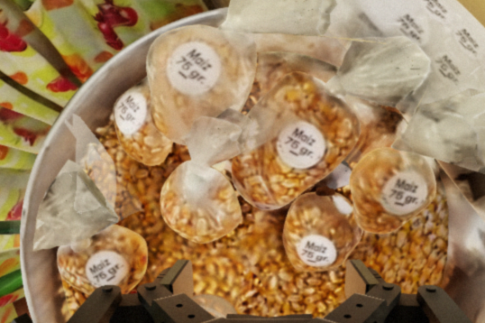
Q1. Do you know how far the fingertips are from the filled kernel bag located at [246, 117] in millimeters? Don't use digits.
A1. Eighty-nine millimetres

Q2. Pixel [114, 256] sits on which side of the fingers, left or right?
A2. Left

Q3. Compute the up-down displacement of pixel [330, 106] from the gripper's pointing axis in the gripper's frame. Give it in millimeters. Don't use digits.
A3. Ninety-seven millimetres up

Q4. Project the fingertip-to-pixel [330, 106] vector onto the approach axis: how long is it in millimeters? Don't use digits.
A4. Thirty millimetres

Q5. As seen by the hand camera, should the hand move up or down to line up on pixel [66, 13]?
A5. Up

